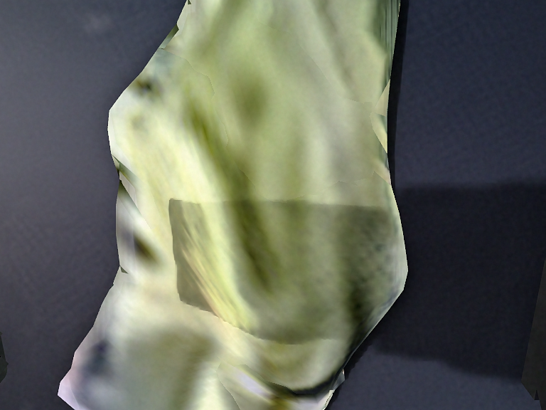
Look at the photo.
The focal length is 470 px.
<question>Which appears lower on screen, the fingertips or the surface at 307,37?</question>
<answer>the fingertips</answer>
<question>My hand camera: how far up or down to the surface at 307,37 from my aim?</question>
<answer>up by 4.0cm</answer>
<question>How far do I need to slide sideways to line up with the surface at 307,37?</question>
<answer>right by 0.7cm</answer>
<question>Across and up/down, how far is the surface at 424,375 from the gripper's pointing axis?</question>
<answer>right by 3.5cm, then down by 3.4cm</answer>
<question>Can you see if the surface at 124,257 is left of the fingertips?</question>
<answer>yep</answer>
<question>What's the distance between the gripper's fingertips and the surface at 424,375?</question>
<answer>approx. 5.7cm</answer>
